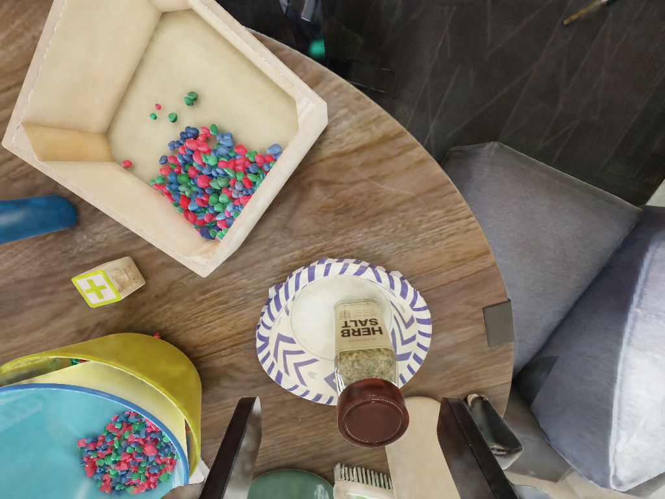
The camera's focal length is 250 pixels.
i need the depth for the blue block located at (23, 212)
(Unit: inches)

Approx. 7.1 in

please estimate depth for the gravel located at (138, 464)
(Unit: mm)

Approx. 237 mm

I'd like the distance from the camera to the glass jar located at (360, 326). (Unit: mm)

Approx. 198 mm

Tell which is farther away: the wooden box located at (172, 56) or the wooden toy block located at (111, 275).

The wooden toy block

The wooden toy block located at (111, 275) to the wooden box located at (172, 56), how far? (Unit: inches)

Approx. 6.9 in

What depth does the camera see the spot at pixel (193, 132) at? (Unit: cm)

Approx. 18.5 cm

